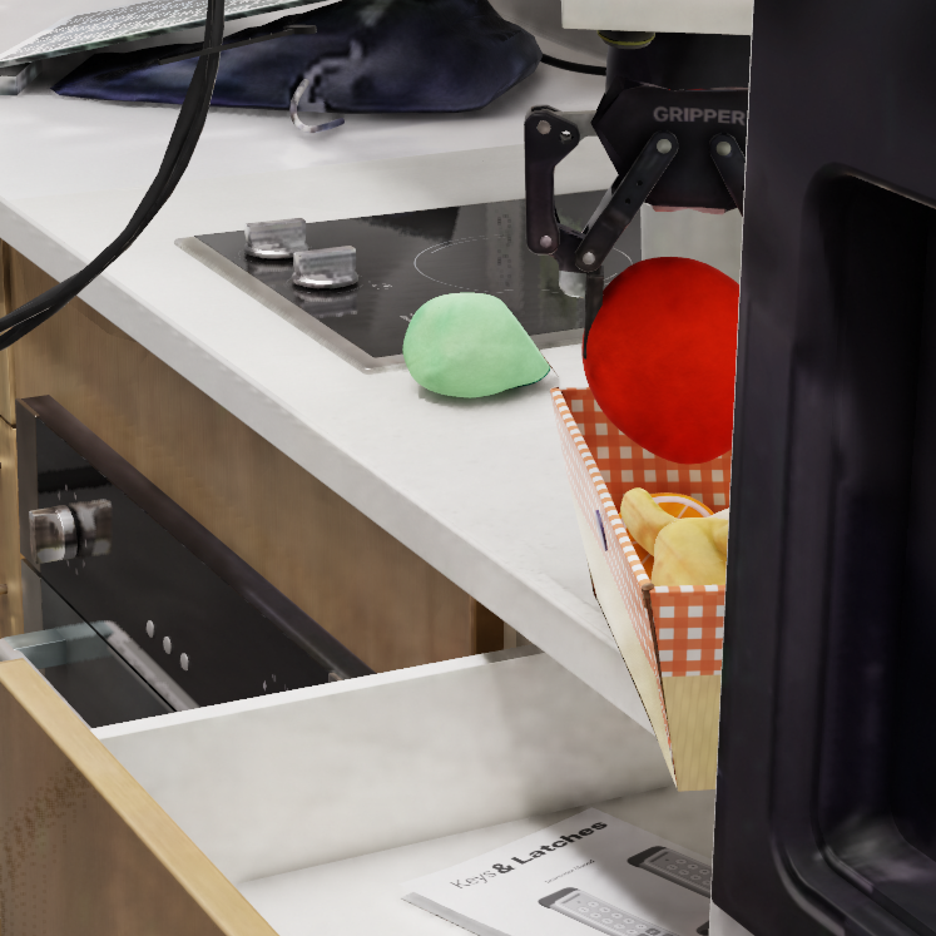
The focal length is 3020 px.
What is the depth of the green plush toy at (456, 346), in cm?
172.9
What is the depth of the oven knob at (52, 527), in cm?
209.1
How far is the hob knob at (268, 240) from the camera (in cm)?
201.3
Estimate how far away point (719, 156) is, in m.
1.243
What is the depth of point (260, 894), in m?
1.491
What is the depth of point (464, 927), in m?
1.460
